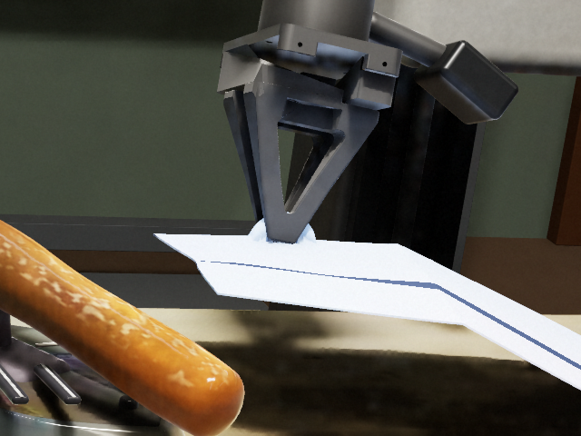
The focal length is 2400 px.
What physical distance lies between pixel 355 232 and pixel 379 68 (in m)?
0.54

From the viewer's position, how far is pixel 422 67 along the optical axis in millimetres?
1256

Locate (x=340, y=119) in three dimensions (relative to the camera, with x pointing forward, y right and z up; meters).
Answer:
(1.201, 0.025, 0.049)

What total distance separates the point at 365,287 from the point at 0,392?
210 mm

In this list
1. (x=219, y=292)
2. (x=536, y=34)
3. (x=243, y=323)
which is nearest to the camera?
(x=219, y=292)

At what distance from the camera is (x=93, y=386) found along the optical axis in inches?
40.57

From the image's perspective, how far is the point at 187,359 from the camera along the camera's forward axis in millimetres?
971

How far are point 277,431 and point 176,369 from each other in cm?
18.8

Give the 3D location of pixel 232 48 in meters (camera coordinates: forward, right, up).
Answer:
(1.241, -0.030, 0.088)

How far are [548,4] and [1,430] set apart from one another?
693 mm

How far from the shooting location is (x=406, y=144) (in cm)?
172.2

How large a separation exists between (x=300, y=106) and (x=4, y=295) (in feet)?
0.79

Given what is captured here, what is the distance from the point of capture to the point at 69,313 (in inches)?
39.32

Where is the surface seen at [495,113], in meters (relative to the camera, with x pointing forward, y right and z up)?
(1.235, 0.105, 0.053)

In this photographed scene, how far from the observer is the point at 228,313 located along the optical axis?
130.0 cm

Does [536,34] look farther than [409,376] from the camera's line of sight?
Yes

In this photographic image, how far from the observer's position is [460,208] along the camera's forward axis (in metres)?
1.74

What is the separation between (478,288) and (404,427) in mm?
101

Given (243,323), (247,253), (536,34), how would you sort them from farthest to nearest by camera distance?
1. (536,34)
2. (243,323)
3. (247,253)

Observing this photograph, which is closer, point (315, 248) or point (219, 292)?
point (219, 292)

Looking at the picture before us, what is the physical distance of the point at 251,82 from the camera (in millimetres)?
1194

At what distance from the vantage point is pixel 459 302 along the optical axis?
115.1cm

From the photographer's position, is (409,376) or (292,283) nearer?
(292,283)
